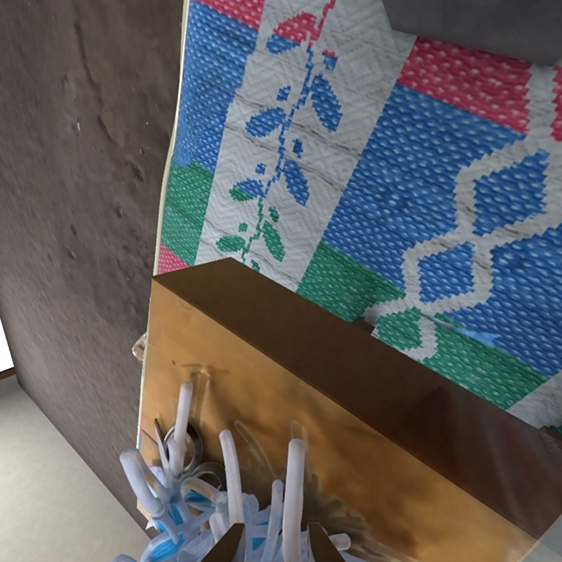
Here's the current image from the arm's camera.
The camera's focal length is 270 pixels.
Please compare pixel (284, 62) and pixel (205, 448) and say which is nearer to the camera. Pixel (205, 448).
What is the Euclidean distance between pixel (433, 108) and pixel (284, 62)? 0.179 m.
Pixel (85, 178) or pixel (116, 355): which one is farther away from the camera? Pixel (116, 355).
